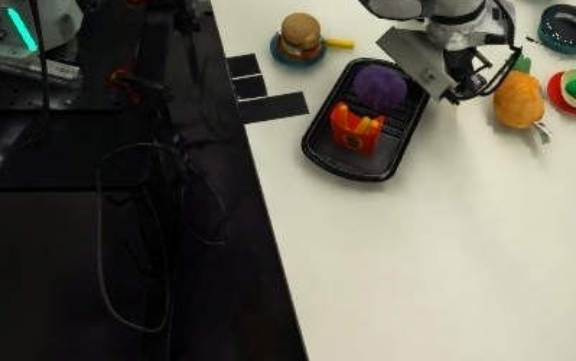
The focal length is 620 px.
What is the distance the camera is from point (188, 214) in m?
1.83

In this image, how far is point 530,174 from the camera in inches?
37.60

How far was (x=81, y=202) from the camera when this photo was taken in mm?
1860

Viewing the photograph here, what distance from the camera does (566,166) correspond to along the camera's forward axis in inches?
37.87

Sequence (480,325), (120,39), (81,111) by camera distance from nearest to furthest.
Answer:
(480,325) < (81,111) < (120,39)

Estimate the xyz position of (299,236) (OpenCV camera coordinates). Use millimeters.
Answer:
(19, 79, 904)

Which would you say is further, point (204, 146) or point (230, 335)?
point (204, 146)

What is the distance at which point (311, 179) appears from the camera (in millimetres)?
956

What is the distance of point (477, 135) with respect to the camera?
39.33 inches

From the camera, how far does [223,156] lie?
1.94 m

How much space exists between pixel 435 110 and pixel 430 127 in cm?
4.0

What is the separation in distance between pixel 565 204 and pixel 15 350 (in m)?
1.34

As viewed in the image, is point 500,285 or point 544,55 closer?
point 500,285

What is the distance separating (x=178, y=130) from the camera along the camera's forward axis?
106.7cm

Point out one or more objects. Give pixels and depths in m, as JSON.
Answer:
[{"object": "purple toy eggplant", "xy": [374, 93], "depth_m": 0.984}, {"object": "orange pineapple", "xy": [526, 91], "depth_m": 0.942}]

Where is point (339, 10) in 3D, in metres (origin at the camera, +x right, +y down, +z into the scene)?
(0.100, -0.322, 1.163)

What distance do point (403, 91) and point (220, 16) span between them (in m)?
0.38

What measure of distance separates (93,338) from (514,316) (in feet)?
3.76
